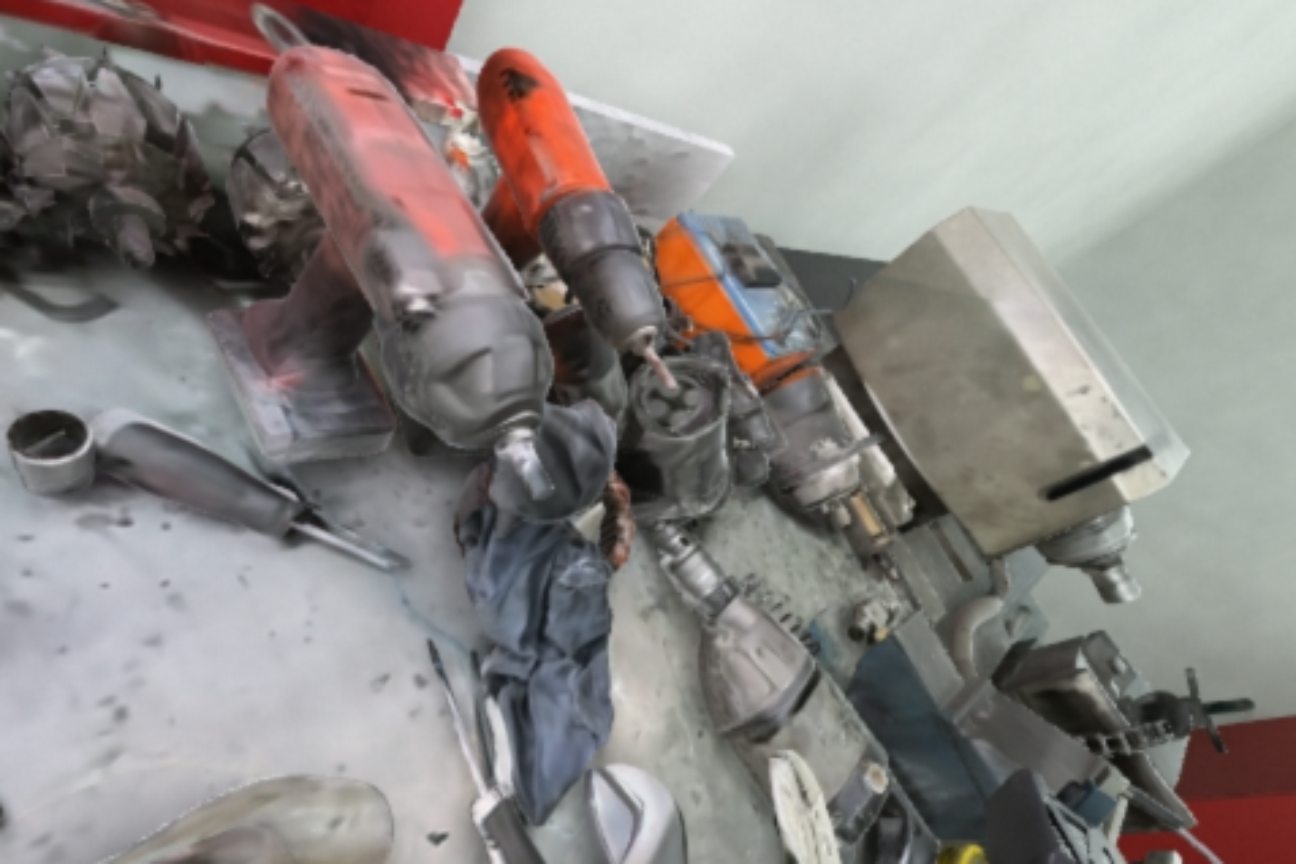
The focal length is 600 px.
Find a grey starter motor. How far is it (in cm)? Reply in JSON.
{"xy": [811, 468], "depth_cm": 58.6}
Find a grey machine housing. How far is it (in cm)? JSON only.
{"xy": [1022, 387], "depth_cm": 60.0}
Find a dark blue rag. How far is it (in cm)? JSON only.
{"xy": [550, 667], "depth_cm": 39.9}
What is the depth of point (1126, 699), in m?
0.688
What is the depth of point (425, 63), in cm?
44.6
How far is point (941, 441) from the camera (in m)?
0.661
